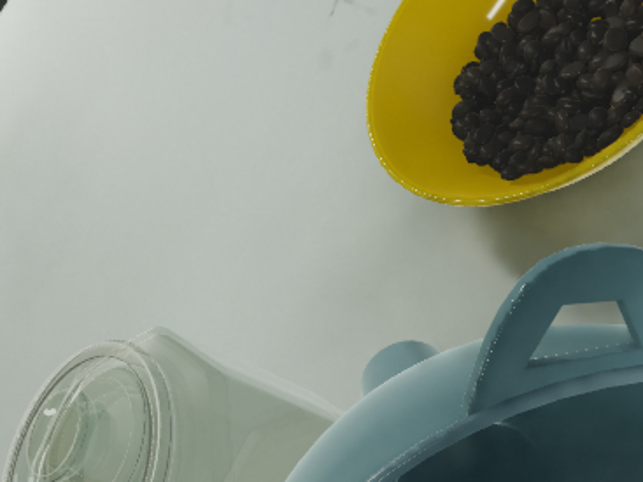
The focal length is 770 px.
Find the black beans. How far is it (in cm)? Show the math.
Pixel: (554, 85)
Opposite edges: (545, 96), (574, 58)
Span in the image = √((574 − 545)² + (96 − 58)²) = 48 px
Actual span ≈ 2.0 cm
Depth = focal length × actual span ÷ span in the image = 770 × 2.0 ÷ 48 = 32.1 cm
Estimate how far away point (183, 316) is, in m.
0.47
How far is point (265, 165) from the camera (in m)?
0.47
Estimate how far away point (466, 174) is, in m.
0.34
